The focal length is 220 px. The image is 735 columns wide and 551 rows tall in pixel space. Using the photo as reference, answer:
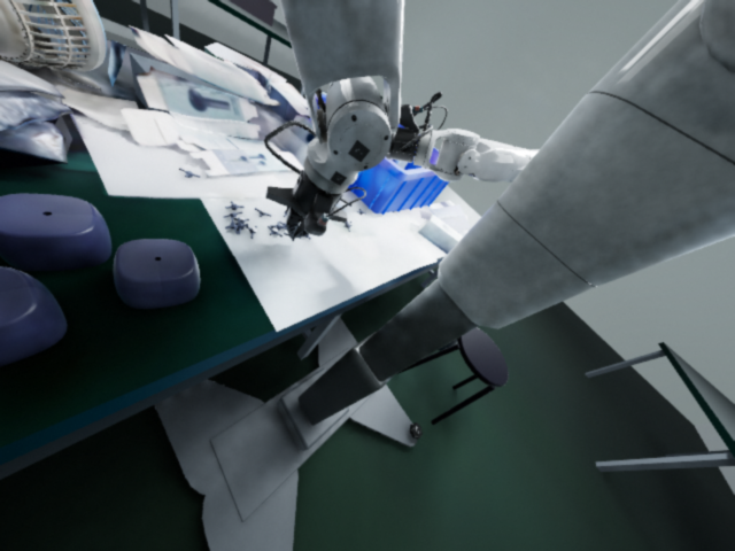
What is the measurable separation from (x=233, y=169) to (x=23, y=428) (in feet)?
1.738

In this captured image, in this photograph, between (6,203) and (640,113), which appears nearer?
(640,113)

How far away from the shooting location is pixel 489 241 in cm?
27.9

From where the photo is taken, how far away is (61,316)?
0.238 m

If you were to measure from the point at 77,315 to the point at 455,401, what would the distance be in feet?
5.376

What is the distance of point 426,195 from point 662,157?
0.903 metres

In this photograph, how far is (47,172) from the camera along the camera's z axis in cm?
34.3

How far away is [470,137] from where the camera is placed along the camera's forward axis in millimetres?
477

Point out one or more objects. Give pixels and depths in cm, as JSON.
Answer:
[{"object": "flat carton", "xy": [269, 162], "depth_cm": 63.4}, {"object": "slate-blue housing", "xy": [149, 280], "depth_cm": 27.1}, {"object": "white sheet", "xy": [114, 167], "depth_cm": 40.3}, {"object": "flattened carton", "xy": [239, 85], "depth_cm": 61.8}]

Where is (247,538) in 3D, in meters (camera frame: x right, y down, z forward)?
(-0.353, 0.776, 0.650)

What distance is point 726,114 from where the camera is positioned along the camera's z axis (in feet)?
0.485

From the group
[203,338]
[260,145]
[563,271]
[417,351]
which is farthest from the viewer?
[260,145]

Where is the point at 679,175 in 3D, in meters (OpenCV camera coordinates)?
(0.235, -0.076, 0.167)

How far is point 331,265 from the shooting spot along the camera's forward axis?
0.524m

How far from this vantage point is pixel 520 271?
0.264 metres

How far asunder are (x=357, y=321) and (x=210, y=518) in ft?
3.138

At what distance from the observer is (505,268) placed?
27.4cm

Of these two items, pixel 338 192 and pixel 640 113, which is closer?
pixel 640 113
